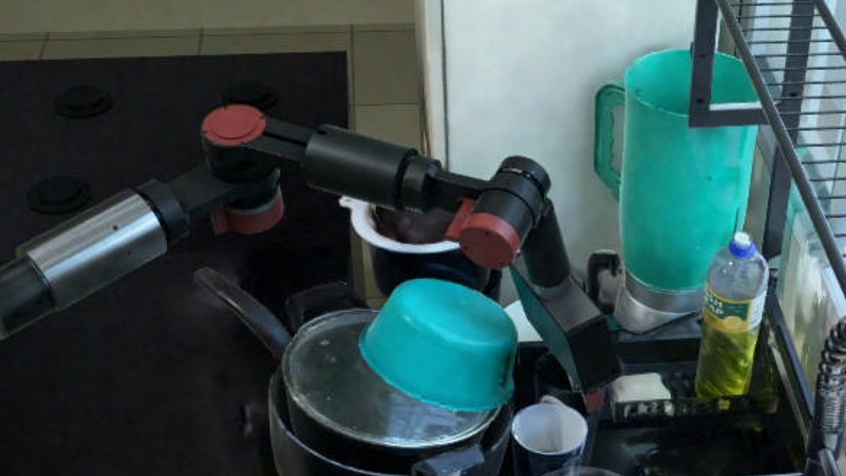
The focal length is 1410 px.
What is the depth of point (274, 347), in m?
1.569
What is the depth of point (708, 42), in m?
1.324
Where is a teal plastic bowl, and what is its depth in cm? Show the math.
Location: (443, 335)
Endpoints: (374, 320), (513, 367)
Size in pixels = √((513 − 374)² + (367 − 320)²) = 147 px
Real size ≈ 15.2 cm
Depth = focal length × real size / size in pixels = 1410 × 15.2 / 147 = 145.8 cm
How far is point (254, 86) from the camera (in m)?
2.195
